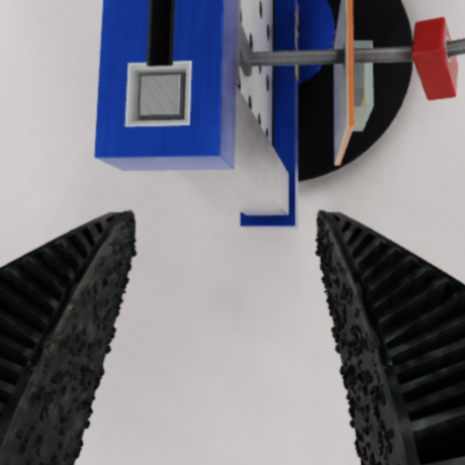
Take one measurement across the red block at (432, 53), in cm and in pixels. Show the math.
True span ≈ 2.8 cm
Edge pixels: (423, 20), (445, 98)
Span in the image = √((445 − 423)² + (98 − 20)²) = 81 px
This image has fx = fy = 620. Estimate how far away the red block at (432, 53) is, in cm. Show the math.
Depth = focal length × true span ÷ span in the image = 620 × 2.8 ÷ 81 = 21.4 cm
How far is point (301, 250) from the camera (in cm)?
34.5
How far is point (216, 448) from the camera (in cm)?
33.5
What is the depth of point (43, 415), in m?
0.090
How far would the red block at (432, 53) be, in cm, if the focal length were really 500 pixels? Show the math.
Depth = focal length × true span ÷ span in the image = 500 × 2.8 ÷ 81 = 17.3 cm
